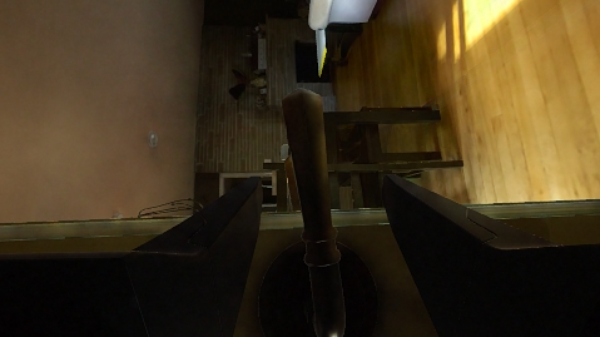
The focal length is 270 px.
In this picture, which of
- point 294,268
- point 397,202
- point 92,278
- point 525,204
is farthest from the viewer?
point 525,204

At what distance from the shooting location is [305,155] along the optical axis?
114mm

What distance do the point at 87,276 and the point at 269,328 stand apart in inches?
5.46

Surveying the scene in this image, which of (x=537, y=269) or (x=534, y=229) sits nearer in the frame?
(x=537, y=269)

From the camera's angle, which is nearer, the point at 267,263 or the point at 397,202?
the point at 397,202

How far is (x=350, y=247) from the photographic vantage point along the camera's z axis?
0.169 meters

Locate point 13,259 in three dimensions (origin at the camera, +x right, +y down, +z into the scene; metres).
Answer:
(-0.035, 0.011, 0.035)

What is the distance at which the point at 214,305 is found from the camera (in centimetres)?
6.4

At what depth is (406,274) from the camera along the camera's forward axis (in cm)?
16.8

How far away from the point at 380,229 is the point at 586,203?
150mm

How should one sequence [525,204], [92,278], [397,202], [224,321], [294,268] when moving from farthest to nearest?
[525,204], [294,268], [397,202], [224,321], [92,278]

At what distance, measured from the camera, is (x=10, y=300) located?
0.037 metres

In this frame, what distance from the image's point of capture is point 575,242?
17.7 centimetres

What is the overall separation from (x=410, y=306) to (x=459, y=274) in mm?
116

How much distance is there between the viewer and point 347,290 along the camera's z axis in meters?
0.157

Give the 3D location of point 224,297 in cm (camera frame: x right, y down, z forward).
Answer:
(-1.9, 3.2, 7.0)

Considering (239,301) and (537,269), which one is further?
(239,301)

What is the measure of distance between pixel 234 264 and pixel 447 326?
0.058 m

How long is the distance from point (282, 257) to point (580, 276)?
5.28 inches

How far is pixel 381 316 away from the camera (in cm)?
16.4

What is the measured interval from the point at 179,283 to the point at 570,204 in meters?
0.248

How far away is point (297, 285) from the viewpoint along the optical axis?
0.156 meters

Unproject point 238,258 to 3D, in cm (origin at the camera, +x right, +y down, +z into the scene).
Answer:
(-1.7, 2.5, 7.9)
